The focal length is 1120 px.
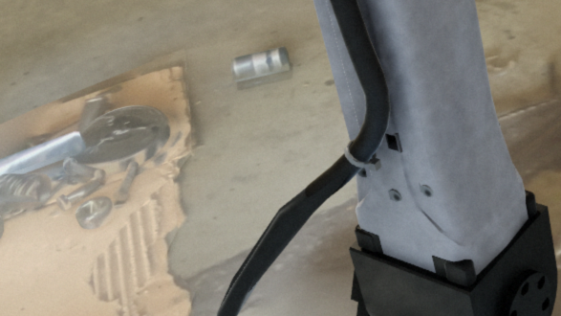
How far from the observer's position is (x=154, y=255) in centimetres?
81.4

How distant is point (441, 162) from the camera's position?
44.8cm

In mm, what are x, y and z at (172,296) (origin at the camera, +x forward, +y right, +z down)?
(773, -74, 95)

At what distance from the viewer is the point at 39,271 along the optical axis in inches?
32.93

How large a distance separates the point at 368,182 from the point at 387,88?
0.227 feet

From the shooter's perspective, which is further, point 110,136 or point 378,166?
point 110,136

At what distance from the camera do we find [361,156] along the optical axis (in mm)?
439

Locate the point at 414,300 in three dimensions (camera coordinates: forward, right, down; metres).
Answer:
(0.497, 0.059, 0.063)

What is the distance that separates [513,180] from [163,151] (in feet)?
1.570

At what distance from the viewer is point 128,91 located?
3.323 feet

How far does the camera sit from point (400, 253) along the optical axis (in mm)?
490

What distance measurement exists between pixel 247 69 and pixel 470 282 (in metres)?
0.522

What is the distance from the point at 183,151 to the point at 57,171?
111 millimetres

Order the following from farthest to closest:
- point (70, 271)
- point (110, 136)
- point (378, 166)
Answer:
1. point (110, 136)
2. point (70, 271)
3. point (378, 166)

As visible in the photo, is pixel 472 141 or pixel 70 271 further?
pixel 70 271

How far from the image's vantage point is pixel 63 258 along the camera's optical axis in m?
0.841

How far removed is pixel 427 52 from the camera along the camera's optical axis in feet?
1.391
